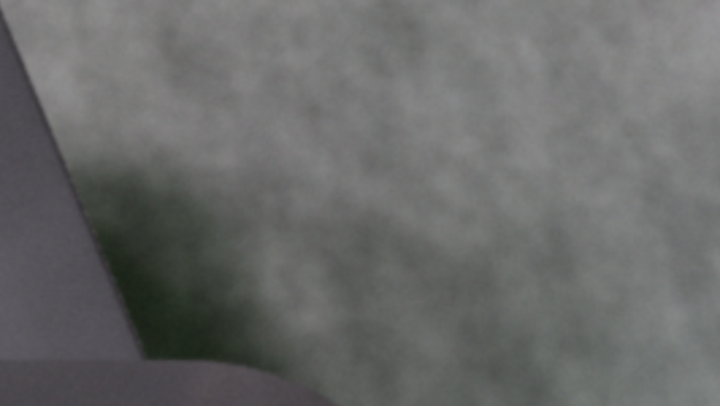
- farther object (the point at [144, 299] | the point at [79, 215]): The point at [144, 299].
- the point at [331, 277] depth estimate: 115.0 centimetres.
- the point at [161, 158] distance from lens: 120.0 centimetres.
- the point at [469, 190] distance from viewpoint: 117.6 centimetres.
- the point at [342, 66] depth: 123.0 centimetres.
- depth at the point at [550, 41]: 123.1 centimetres.
